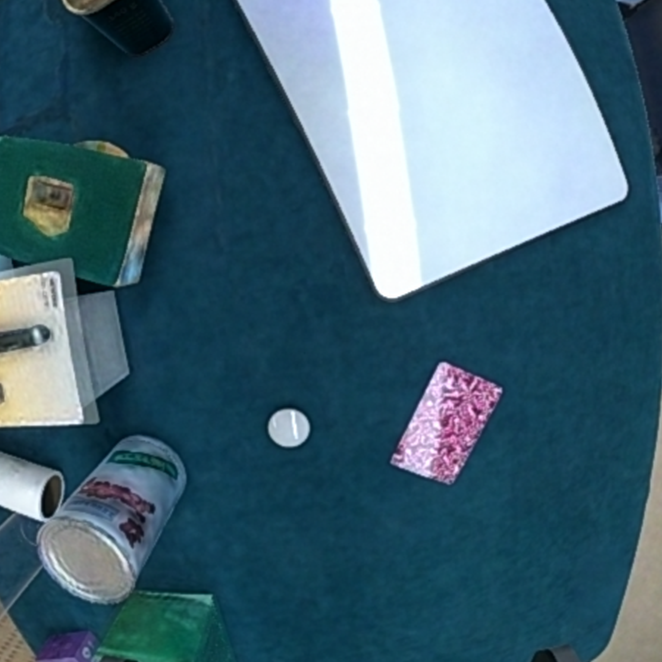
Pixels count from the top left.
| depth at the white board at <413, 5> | 275mm |
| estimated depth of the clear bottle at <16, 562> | 286mm |
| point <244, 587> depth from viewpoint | 364mm |
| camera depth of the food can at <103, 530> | 217mm |
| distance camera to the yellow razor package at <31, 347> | 236mm |
